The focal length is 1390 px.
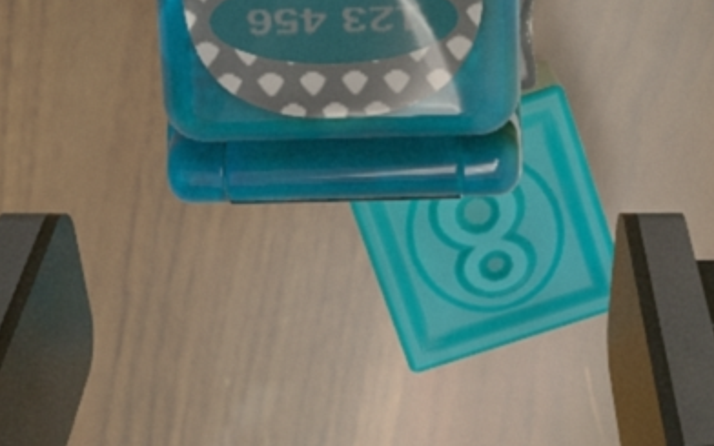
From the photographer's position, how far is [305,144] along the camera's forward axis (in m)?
0.197

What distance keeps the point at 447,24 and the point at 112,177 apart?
0.675 feet

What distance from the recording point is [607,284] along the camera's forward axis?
31.9 centimetres

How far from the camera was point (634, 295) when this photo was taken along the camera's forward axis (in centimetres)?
13.8

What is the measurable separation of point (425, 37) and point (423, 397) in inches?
8.32

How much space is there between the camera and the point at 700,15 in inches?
14.02

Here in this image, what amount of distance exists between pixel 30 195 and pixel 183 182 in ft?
0.631

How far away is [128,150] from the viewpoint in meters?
0.375

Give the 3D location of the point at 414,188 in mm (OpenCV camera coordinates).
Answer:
(8, -5, 198)

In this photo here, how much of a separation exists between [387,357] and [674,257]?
0.246m

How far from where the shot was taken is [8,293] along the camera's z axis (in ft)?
0.460

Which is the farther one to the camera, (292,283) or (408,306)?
(292,283)

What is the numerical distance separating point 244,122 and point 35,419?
6.2 centimetres

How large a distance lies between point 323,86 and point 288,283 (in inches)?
7.64

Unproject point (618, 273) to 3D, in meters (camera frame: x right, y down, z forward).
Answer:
(0.029, 0.006, 0.151)

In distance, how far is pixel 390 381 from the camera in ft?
1.262

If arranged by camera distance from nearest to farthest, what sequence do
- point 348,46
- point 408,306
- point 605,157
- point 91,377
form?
point 348,46 < point 408,306 < point 605,157 < point 91,377

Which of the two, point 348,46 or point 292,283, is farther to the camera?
point 292,283

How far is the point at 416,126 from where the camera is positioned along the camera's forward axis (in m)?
0.192

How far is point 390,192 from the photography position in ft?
0.651

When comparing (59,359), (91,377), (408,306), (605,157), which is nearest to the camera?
(59,359)

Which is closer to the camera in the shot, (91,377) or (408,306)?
(408,306)

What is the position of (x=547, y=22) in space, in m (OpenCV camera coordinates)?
(0.050, -0.052, 0.359)
